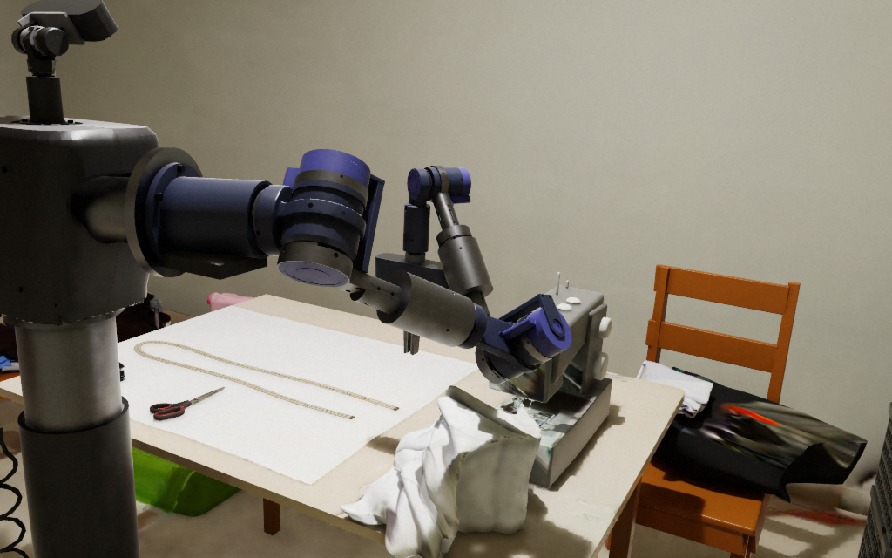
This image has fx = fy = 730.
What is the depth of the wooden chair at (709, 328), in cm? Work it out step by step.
Real span ≈ 39.4 cm
Endpoints: (652, 318), (789, 343)
Apparent span = √((789 − 652)² + (343 − 318)²) = 139 px
Distance = focal length × real span ÷ apparent span = 730 × 39.4 ÷ 139 = 206.9 cm
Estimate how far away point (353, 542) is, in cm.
247.6
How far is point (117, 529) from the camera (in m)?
1.18
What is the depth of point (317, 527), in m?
2.55
